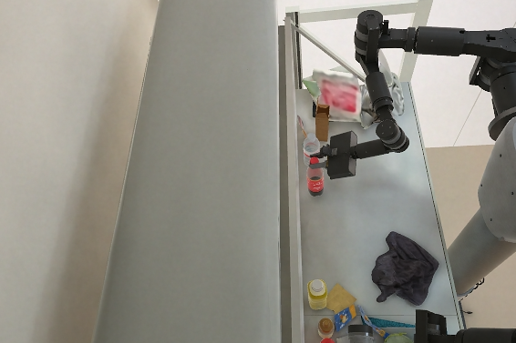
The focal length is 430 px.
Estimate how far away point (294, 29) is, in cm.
156.5
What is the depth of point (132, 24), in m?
1.699
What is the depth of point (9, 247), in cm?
94.4
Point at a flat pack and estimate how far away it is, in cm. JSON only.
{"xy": [334, 90], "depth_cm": 175.3}
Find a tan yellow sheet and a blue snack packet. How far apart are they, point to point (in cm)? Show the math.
Tan yellow sheet: at (335, 296), depth ≈ 139.5 cm
Blue snack packet: at (343, 318), depth ≈ 134.9 cm
Offset in the image plane ≈ 5.9 cm
Depth offset = 139.5 - 134.9 = 4.6 cm
Total distance = √(offset in the image plane² + depth offset²) = √(5.9² + 4.6²) = 7.5 cm
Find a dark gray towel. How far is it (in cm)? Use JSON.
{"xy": [408, 266], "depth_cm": 138.3}
